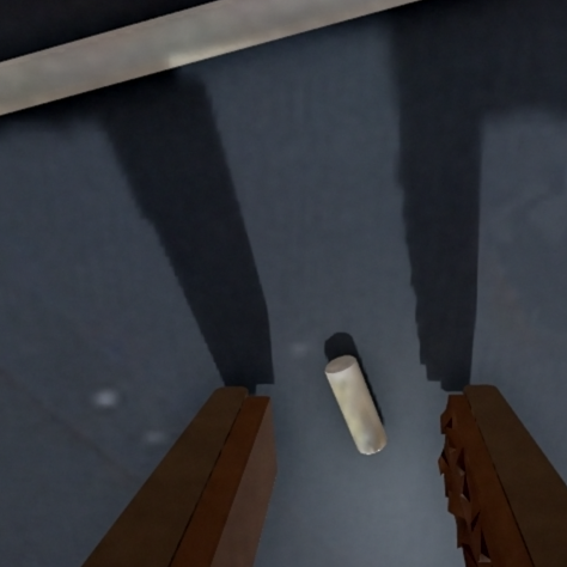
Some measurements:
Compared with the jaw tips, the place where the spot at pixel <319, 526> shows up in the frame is lower.
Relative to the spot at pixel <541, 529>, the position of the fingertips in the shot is higher.
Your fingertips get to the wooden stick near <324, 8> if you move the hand 0 inches to the left, 2 inches up and 0 inches forward.
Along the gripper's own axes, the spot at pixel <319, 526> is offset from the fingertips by 0 inches to the left, 1 inch down and 0 inches forward.
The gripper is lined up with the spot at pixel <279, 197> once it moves 0 inches to the left and 1 inch up.
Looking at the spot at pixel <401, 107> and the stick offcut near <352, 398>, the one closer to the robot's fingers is the stick offcut near <352, 398>.
